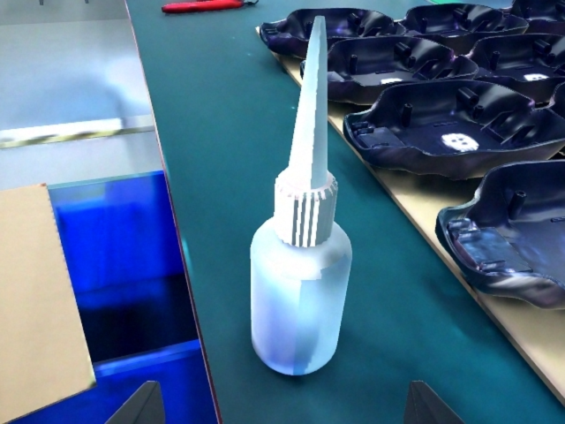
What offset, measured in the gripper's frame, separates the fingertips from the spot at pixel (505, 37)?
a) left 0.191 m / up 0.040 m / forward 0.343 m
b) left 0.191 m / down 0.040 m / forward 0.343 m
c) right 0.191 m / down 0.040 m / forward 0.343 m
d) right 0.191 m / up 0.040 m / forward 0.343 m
d
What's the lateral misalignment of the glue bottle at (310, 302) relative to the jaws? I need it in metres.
Right 0.008 m
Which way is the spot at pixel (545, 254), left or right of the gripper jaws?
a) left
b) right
b
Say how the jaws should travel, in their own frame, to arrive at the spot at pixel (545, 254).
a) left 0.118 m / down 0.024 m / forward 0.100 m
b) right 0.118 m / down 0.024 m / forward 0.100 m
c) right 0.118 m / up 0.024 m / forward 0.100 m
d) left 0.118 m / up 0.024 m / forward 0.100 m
b
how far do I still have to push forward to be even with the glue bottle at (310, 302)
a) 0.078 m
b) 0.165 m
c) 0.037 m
c
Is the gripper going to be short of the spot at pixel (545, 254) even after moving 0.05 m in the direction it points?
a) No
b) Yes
b
